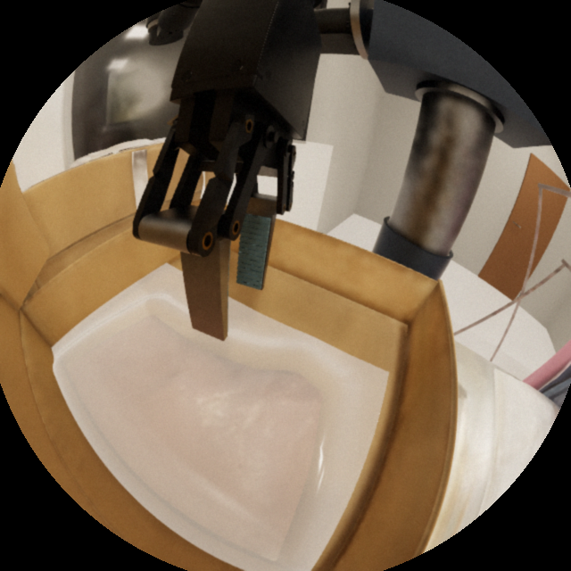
Tell me whether the clothes rack located at (x=519, y=297) is closer to the camera than the point at (x=69, y=291).
No
whats closer to the camera the point at (x=191, y=233) or the point at (x=429, y=156)
The point at (x=191, y=233)
The clothes rack located at (x=519, y=297) from the point at (x=420, y=376), distance?
Approximately 146.1 cm
please estimate depth for the point at (x=429, y=401)
Approximately 11.9 cm
Camera-to-point at (x=420, y=376) range?
Approximately 15.4 cm
The point at (x=255, y=136) is how far from the camera?
Approximately 7.2 cm
What's the camera depth reading for the point at (x=428, y=297)?
Approximately 21.6 cm
